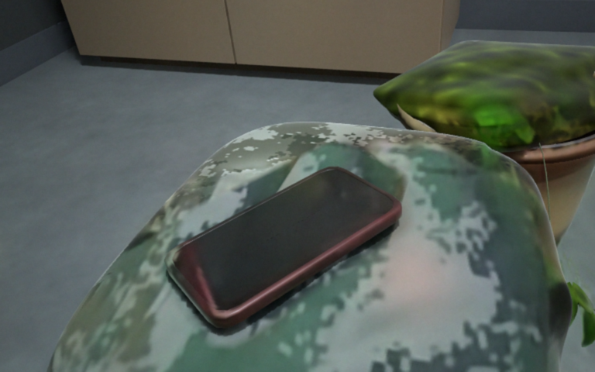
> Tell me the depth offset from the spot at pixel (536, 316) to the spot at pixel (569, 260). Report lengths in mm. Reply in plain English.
459 mm behind.
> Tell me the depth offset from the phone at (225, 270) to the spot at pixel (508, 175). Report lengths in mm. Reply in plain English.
82 mm behind.
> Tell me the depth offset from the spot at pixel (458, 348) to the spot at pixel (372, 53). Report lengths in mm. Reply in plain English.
988 mm behind.
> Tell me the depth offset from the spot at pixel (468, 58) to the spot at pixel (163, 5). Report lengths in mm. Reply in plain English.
651 mm behind.
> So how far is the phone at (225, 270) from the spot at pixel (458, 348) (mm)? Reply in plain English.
Close to 149 mm.
